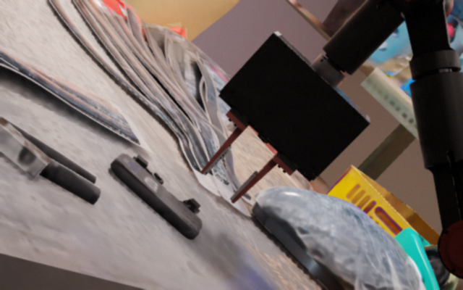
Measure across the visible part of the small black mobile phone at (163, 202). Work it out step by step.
Real size ≈ 11.2 cm
Edges: (115, 159), (198, 234)
Size in the image = √((198 - 115)² + (234 - 159)²) = 112 px
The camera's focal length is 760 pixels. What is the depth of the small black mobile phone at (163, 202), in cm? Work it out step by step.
Distance from the camera = focal length · real size / size in the image = 760 · 11.2 / 112 = 76.0 cm
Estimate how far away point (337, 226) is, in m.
1.000
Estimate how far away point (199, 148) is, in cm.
105.2
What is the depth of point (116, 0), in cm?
151.0
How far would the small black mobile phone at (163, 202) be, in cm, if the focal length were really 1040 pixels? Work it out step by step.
Distance from the camera = focal length · real size / size in the image = 1040 · 11.2 / 112 = 104.0 cm
